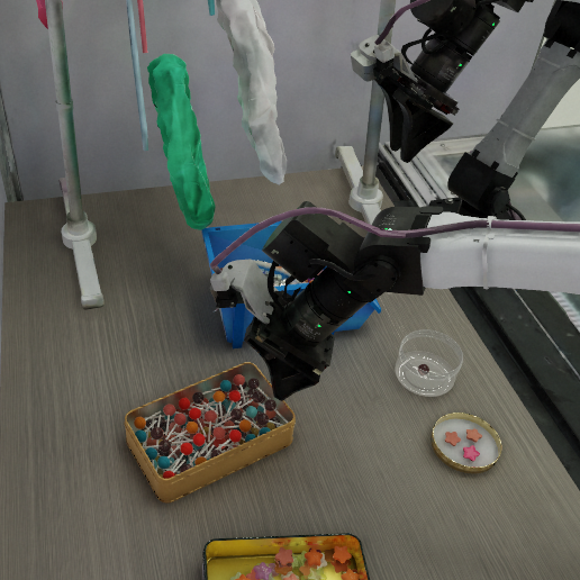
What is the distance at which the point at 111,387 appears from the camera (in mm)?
970

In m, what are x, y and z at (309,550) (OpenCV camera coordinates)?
(0.020, 0.294, 0.815)

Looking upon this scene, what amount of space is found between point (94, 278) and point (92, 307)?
1.98 inches

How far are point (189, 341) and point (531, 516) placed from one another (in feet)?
1.631

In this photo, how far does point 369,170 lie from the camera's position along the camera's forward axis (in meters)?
1.269

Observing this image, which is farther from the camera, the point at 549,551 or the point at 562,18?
the point at 562,18

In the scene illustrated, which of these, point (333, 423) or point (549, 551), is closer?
point (549, 551)

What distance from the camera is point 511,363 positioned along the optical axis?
1088 mm

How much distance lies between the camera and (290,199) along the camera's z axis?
4.370 ft

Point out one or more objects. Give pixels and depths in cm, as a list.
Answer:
- round jar lid (487, 452): 95.3 cm
- clear jar (416, 379): 99.4 cm
- green wrinkled cylinder (171, 117): 95.7 cm

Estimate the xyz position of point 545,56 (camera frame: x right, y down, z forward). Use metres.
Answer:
(0.370, -0.343, 1.114)

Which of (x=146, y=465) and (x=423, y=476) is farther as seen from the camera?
(x=423, y=476)

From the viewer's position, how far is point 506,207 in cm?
120.7

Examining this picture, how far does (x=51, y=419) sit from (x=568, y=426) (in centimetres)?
68.4

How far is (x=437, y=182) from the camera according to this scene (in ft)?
4.583

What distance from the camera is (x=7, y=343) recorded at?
1009mm

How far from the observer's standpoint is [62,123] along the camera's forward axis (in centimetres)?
103.4

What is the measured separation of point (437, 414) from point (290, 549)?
29.4cm
